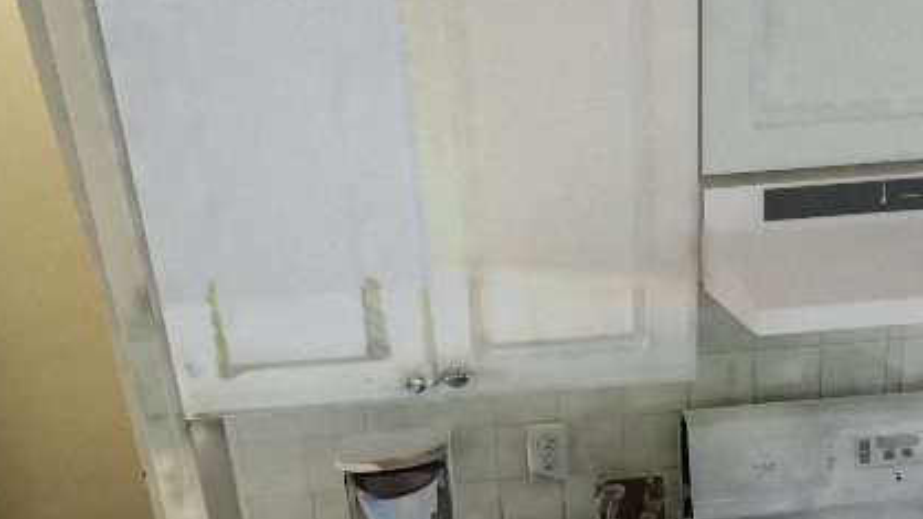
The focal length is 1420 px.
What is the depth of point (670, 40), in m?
1.779
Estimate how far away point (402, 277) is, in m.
1.941
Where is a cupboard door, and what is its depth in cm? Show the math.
Location: (513, 157)
Opposite edges: (404, 43), (697, 21)
Apparent size = sqrt((697 - 404)**2 + (43 - 21)**2) = 294 px
Physical size ~ 36.6 cm
Depth = focal length * physical size / apparent size = 1420 * 36.6 / 294 = 176.8 cm
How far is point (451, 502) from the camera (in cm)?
223.5
